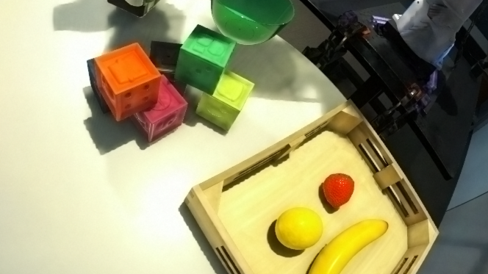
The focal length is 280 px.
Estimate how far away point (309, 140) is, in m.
0.406
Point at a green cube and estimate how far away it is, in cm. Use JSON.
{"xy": [203, 56], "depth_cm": 30.9}
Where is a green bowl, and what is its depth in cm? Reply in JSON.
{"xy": [257, 9], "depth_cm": 53.4}
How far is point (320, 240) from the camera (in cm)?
31.7
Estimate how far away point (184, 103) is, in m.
0.333
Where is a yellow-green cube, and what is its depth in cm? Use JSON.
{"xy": [213, 105], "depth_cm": 36.8}
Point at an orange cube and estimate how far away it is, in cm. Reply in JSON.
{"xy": [133, 73], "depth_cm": 27.5}
